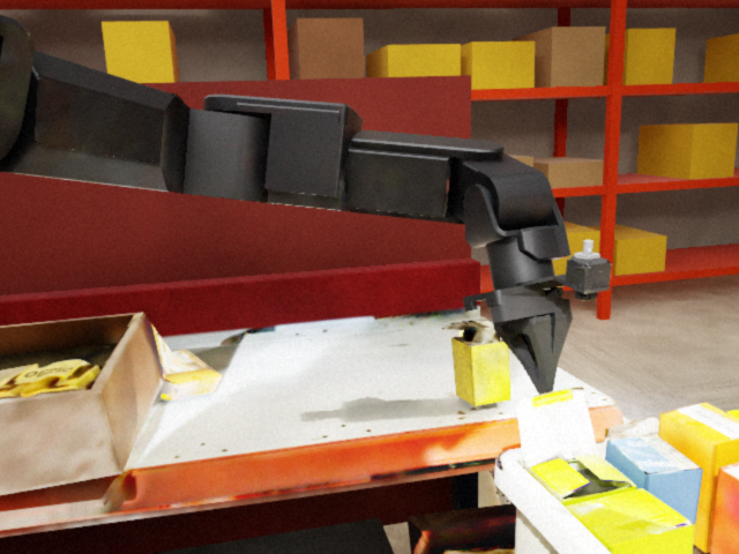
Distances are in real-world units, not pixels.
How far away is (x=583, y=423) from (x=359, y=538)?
744mm

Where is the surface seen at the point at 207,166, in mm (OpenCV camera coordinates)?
(-164, -111, 654)

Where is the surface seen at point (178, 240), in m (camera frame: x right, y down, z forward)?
(-0.318, -0.061, 1.079)

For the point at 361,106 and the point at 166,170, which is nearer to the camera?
the point at 166,170

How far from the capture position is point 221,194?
658 mm

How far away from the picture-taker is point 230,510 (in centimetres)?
120.6

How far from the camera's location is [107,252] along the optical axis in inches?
41.68

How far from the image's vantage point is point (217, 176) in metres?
0.66

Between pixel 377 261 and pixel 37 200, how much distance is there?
0.56 meters

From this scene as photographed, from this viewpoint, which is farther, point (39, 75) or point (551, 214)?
point (551, 214)

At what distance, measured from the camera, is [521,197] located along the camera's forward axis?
1.909 ft

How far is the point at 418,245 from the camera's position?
3.852ft

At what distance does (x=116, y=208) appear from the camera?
1.05 m

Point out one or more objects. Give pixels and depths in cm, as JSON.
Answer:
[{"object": "yellow white box", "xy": [185, 382], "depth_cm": 83.9}, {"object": "open yellow box", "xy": [491, 379], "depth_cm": 77.1}]

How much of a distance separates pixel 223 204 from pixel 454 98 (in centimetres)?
43.7

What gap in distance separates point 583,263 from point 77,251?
838 millimetres

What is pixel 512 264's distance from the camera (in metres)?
0.58

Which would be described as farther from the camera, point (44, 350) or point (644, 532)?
point (44, 350)
